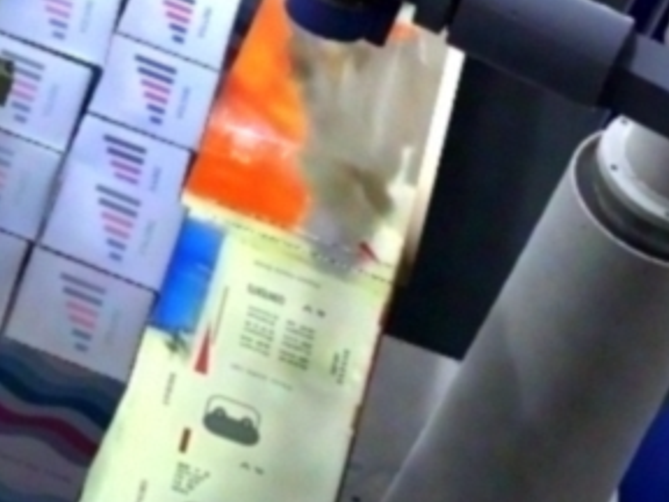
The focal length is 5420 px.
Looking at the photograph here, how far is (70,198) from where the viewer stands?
3764 mm

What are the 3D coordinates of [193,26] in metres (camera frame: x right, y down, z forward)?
(-0.107, -0.171, 4.129)

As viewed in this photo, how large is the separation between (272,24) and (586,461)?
1.493ft

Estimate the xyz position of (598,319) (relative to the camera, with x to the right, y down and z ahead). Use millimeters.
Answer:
(218, 57, 4474)

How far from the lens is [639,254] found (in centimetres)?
442.2

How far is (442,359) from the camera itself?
5.005 meters

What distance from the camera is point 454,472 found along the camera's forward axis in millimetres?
4636

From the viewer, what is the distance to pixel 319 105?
4496mm

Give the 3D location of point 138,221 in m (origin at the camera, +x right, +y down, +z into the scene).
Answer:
(-0.137, -0.020, 3.771)

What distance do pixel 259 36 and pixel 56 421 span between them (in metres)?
0.902

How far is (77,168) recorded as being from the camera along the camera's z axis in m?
3.788

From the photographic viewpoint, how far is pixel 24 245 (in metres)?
3.716

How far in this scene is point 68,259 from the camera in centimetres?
372.5

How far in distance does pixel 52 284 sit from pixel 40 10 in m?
0.276

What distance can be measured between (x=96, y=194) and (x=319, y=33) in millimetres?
259

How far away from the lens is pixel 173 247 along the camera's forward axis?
3.765 meters

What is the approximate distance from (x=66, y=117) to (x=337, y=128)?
0.690m
